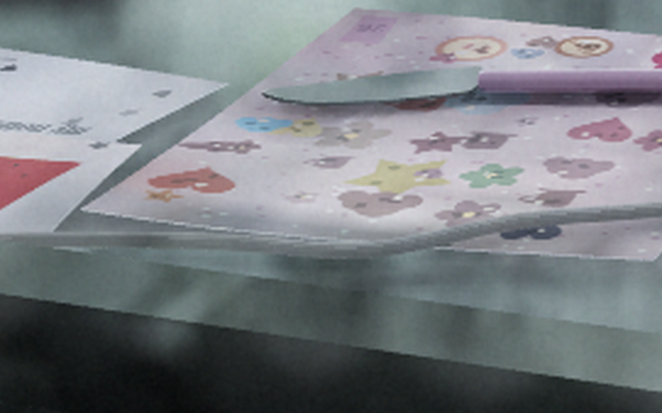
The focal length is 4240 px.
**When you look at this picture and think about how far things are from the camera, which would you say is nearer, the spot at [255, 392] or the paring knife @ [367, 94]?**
Going with the spot at [255, 392].

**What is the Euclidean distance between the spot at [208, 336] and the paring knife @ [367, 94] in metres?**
~0.28m

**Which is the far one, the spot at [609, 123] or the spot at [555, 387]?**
The spot at [609, 123], by depth.

